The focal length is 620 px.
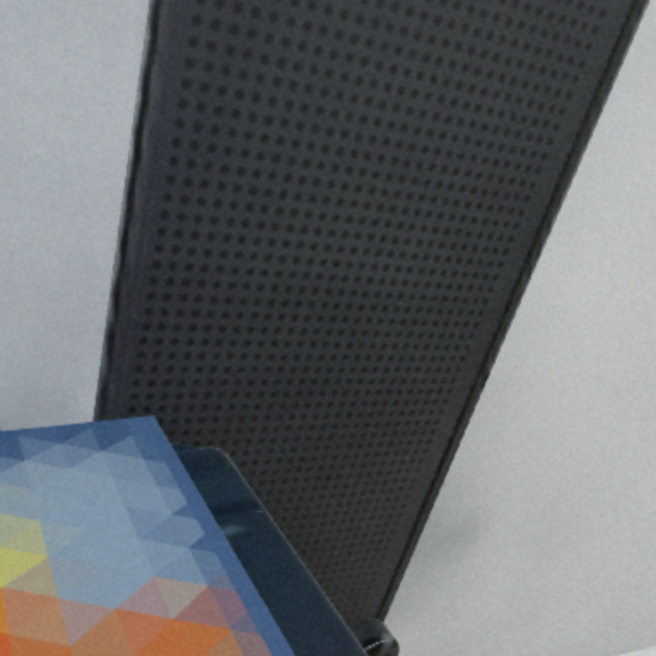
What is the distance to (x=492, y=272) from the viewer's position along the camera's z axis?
1.563ft

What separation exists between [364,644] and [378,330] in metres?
0.210

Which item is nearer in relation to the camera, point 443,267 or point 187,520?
point 187,520

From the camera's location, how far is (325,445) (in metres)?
0.477

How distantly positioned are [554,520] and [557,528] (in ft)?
0.062

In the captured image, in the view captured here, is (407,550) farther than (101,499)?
Yes

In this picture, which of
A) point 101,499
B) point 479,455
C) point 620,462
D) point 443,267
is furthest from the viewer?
point 620,462

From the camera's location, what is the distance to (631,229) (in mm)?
528

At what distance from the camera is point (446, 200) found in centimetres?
42.5

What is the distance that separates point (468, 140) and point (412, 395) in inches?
7.66

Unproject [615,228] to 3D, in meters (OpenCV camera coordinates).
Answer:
(0.221, -0.078, 0.518)

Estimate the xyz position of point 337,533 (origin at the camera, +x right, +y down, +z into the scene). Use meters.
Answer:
(0.006, 0.178, 0.534)

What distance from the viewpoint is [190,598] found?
8.32 inches

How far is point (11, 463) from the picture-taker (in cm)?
25.0

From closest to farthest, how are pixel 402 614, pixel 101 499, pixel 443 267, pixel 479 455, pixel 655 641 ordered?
pixel 101 499
pixel 443 267
pixel 479 455
pixel 402 614
pixel 655 641

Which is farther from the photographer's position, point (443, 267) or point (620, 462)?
point (620, 462)

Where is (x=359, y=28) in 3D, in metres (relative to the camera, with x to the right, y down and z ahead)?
(0.015, -0.163, 0.342)

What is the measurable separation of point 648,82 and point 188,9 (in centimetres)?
33.3

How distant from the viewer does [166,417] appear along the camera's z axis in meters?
0.396

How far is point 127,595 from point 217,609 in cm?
3.2

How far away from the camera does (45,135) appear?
28.8 centimetres

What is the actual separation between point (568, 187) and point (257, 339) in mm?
252

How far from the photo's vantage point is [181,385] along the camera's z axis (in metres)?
0.390
